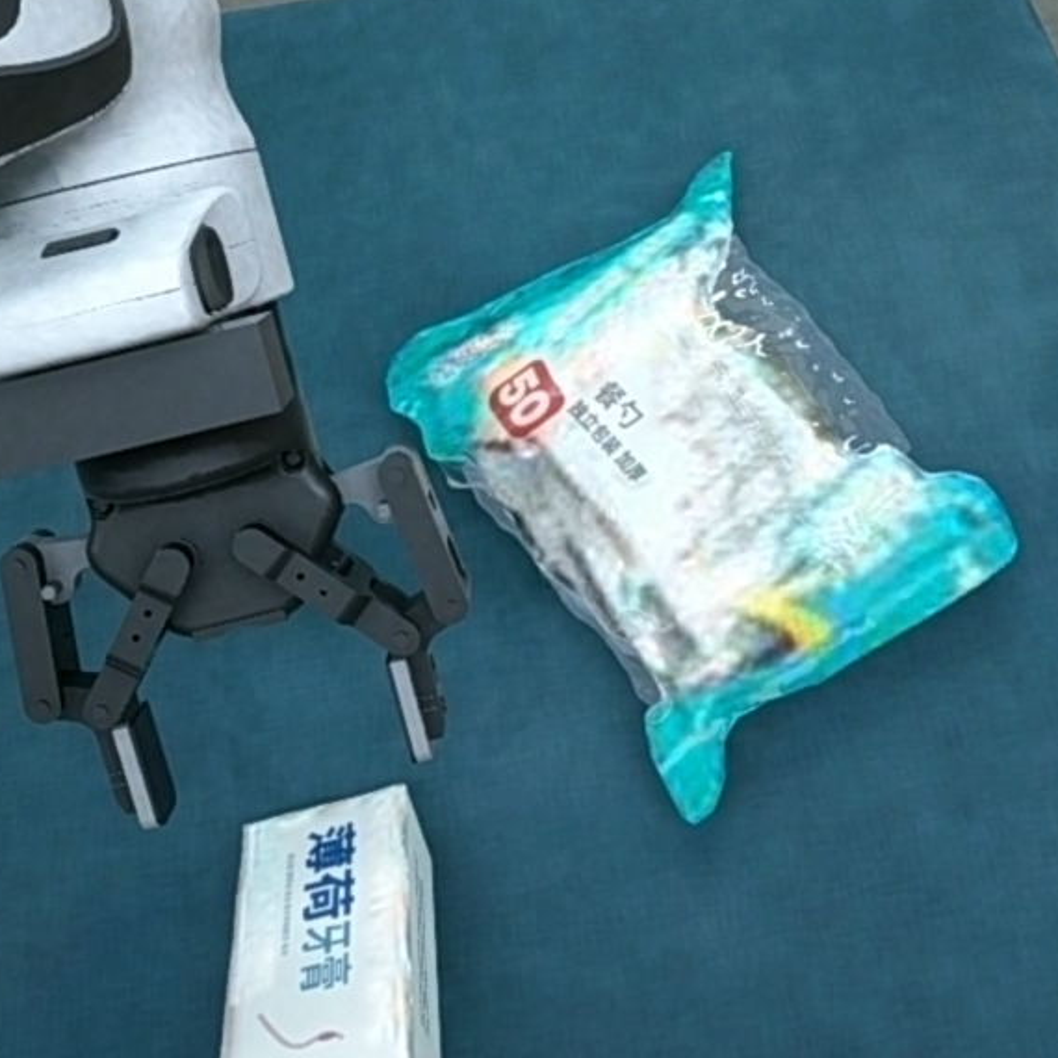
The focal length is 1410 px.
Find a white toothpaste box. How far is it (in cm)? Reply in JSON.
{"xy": [327, 1029], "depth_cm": 42.7}
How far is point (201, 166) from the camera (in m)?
0.417
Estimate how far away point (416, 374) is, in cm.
60.3
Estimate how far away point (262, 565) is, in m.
0.448
